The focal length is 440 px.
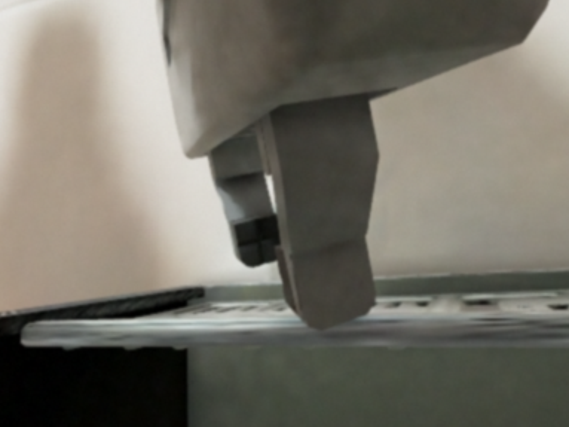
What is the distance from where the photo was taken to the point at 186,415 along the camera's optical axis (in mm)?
274

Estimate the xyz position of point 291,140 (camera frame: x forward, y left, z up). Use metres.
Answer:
(0.081, -0.002, 0.014)

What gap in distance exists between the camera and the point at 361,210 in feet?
0.305

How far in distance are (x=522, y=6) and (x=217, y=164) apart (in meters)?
0.140

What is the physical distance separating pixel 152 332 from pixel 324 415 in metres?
0.141

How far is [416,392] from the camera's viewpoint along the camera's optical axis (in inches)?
8.90

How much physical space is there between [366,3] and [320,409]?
0.786 ft

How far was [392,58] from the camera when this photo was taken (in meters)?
0.047

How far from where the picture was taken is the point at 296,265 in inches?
3.73

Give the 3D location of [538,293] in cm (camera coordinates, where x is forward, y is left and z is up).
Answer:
(19.7, -11.7, -3.6)

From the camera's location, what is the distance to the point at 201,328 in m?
0.132

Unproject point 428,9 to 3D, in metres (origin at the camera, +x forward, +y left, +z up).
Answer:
(0.042, -0.015, 0.021)

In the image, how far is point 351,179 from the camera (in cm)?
8.7

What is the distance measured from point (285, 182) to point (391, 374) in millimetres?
181

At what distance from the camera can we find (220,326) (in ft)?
0.425

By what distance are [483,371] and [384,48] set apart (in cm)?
21.2

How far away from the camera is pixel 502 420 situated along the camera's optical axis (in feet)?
0.690

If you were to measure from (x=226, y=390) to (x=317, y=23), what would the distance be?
25.8 centimetres
